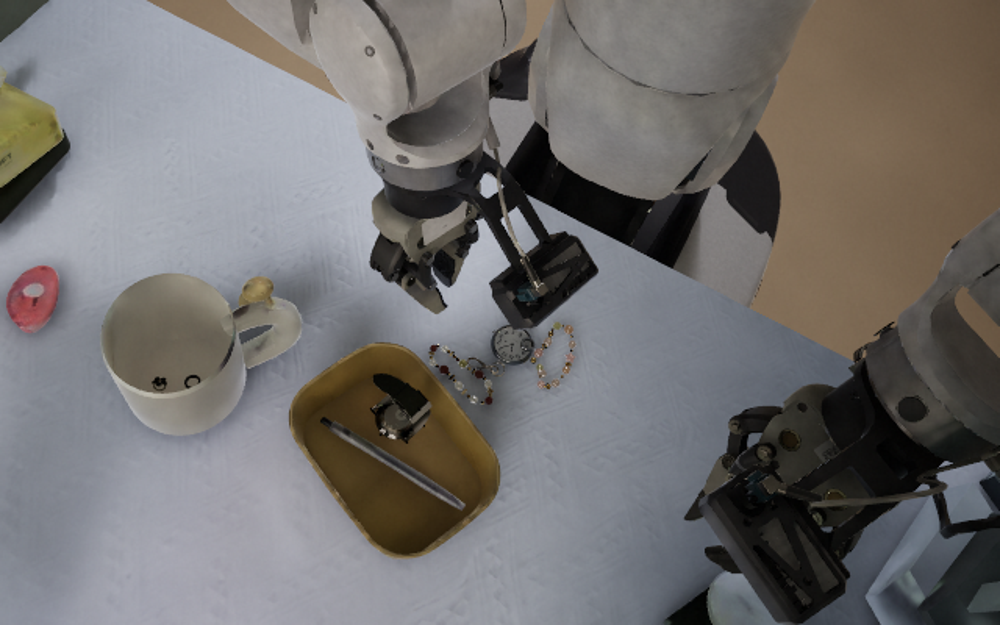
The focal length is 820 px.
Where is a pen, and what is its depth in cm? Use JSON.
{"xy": [380, 455], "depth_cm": 69.5}
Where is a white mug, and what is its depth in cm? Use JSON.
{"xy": [161, 341], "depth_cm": 71.8}
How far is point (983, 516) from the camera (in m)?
0.701
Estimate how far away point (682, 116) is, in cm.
74.4
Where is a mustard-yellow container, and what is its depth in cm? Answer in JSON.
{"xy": [349, 391], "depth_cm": 72.6}
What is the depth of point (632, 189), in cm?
87.6
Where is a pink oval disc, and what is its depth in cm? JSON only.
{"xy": [33, 313], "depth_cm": 70.6}
